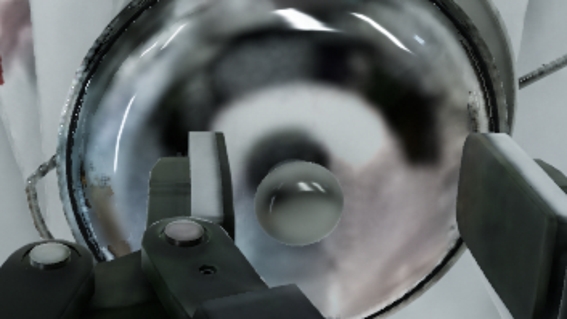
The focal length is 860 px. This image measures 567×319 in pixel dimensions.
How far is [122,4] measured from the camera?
0.637ft

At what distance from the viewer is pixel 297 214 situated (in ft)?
0.554

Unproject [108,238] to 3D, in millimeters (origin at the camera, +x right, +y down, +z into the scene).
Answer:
(-37, 17, 183)

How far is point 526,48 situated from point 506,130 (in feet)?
0.290

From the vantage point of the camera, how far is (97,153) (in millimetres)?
173

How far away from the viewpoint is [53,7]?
0.228 metres

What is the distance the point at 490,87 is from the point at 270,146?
0.049m

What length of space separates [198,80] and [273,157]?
0.076 feet

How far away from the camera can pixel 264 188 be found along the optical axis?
0.169 m

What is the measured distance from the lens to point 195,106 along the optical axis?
6.64 inches

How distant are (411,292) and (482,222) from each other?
0.170 ft

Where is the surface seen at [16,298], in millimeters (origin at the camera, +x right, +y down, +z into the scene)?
(-33, 17, 104)

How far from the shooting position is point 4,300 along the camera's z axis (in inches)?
4.08

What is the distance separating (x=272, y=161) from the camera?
0.177 m

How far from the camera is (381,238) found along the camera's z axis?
0.620 feet

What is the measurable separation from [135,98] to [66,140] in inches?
0.81

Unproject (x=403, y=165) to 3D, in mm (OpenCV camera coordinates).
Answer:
(24, 1, 182)
